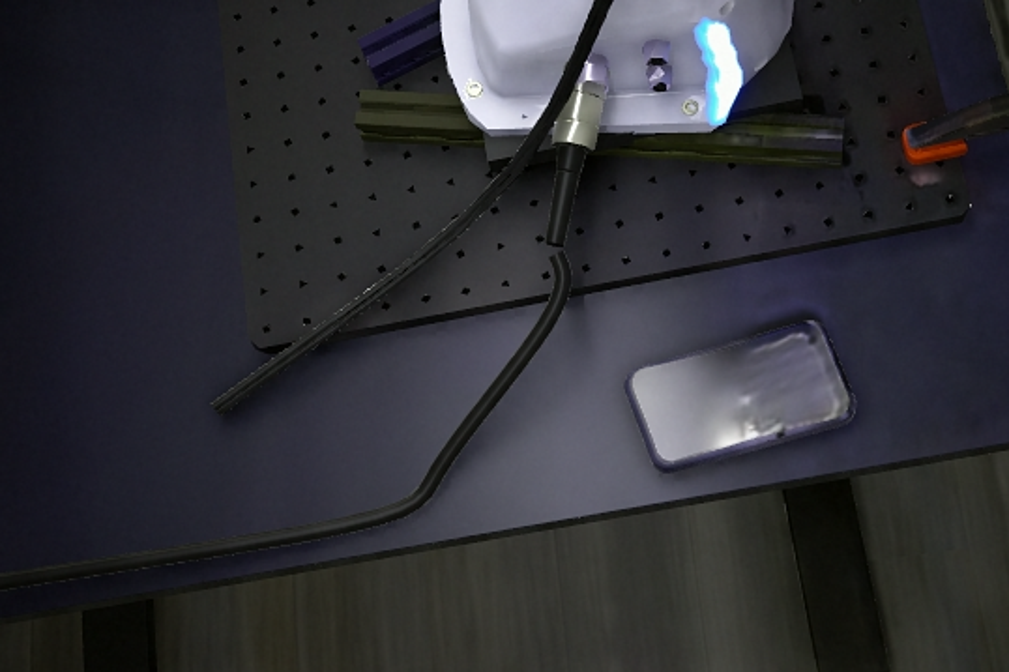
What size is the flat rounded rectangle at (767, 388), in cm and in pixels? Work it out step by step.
True size ≈ 12.6 cm
Opposite edges: (638, 425), (842, 368)
Size in pixels = sqrt((842 - 638)^2 + (425 - 368)^2) = 212 px
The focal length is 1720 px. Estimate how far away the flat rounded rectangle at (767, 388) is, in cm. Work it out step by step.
Distance = focal length * true size / size in pixels = 1720 * 12.6 / 212 = 102.2 cm
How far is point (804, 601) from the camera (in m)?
1.831
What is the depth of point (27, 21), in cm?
118.8
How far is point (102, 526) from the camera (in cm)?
105.3
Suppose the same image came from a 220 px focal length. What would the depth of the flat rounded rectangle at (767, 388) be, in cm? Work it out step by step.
Distance = focal length * true size / size in pixels = 220 * 12.6 / 212 = 13.1 cm
